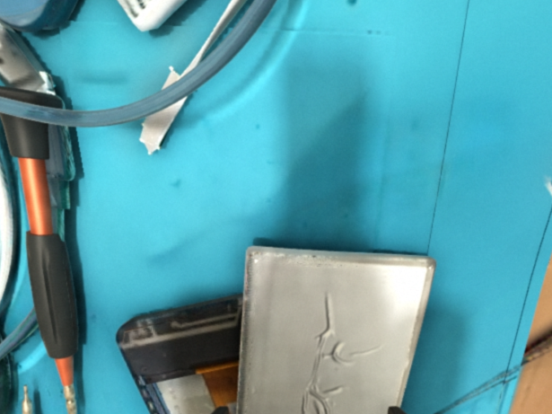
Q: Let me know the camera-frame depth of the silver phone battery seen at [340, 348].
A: about 104 mm
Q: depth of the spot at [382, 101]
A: about 109 mm
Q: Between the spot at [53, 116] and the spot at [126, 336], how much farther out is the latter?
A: about 35 mm
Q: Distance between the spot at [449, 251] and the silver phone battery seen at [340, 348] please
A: about 50 mm
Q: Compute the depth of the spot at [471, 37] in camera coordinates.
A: about 105 mm
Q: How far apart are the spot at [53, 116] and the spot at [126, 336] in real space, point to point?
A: about 75 mm
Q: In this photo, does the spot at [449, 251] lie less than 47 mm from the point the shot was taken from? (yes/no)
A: no
